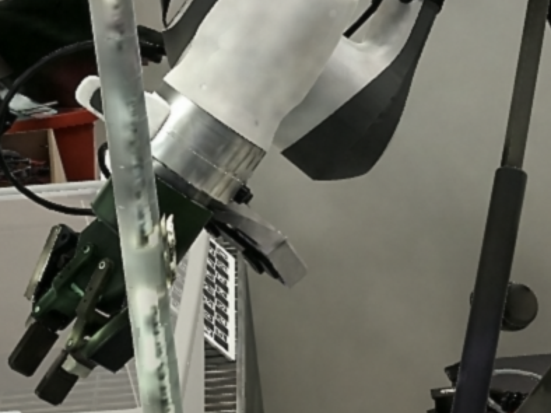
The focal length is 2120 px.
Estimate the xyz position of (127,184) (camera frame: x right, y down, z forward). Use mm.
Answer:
(-85, -13, 1228)

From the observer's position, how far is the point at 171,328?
4.159 feet

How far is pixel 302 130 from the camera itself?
5.006ft

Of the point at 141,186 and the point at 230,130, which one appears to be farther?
the point at 230,130

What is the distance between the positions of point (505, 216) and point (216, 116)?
209mm

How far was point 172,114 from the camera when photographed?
4.696 ft

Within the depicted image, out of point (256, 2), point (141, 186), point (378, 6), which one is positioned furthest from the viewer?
point (378, 6)

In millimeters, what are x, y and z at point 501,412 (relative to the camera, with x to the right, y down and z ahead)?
(197, 180, 1866)

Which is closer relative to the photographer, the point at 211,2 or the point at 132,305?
the point at 132,305

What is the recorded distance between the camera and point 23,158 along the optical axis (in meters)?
2.252

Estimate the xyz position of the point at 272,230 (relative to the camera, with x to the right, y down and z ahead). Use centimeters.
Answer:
(-0.2, 1.6, 147.4)

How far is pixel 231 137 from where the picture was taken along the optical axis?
4.689 feet

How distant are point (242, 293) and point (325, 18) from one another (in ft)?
3.369

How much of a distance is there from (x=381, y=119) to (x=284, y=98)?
109mm

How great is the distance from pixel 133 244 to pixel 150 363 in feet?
0.249

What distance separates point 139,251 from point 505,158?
0.268 meters

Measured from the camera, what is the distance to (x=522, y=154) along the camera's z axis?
4.506ft

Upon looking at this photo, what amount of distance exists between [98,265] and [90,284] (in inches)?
0.58

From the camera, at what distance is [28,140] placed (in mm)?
2326

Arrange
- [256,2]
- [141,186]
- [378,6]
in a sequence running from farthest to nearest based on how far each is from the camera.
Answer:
[378,6], [256,2], [141,186]

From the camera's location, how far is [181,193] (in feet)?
4.726

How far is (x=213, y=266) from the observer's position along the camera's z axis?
2.382 metres
